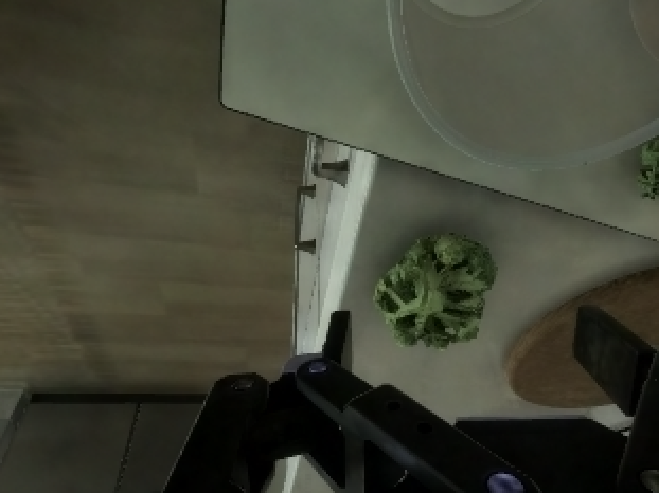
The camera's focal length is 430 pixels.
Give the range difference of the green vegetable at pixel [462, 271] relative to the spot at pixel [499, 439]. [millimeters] 101
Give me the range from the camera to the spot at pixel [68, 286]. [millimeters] 1688
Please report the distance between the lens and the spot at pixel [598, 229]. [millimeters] 205
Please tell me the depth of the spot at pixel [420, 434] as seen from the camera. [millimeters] 78
